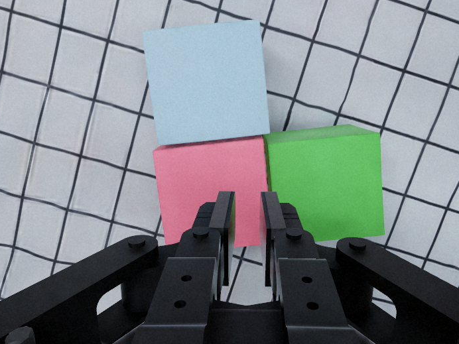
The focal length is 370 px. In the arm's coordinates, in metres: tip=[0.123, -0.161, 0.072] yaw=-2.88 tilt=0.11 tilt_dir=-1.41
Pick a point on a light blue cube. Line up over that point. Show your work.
Light blue cube: at (225, 59)
Spot straight below the gripper: (246, 175)
Gap right in the picture ~ -0.014 m
Gap up in the picture ~ 0.073 m
Picture right, in the arm's axes = (cos(yaw), sin(yaw)) = (cos(-2.88), sin(-2.88)) = (-0.966, -0.259)
Picture up, in the arm's axes = (-sin(yaw), cos(yaw)) = (0.259, -0.966)
Move = gap right * picture right + gap up * picture up = -0.014 * (-0.966, -0.259) + 0.073 * (0.259, -0.966) = (0.032, -0.067) m
Goal = tip + move = (0.123, -0.161) + (0.032, -0.067) = (0.155, -0.228) m
Distance to move = sqrt(0.032**2 + (-0.067)**2) = 0.074 m
Lined up before the move (within 0.02 m)? 0.074 >= 0.02, so no
